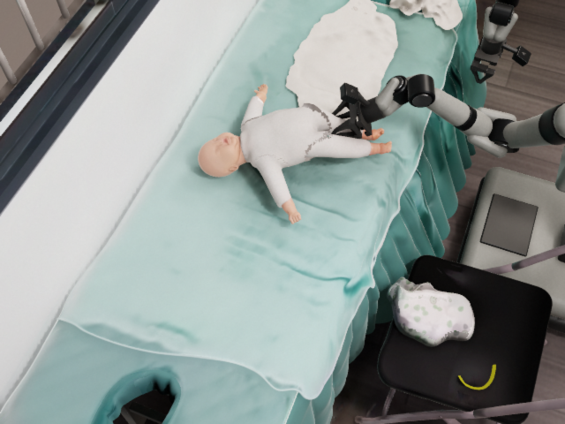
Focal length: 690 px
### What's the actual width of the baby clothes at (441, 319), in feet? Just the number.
0.5

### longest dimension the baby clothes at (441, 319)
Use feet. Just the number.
0.8

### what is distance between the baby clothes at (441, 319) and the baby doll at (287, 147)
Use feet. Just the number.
2.0

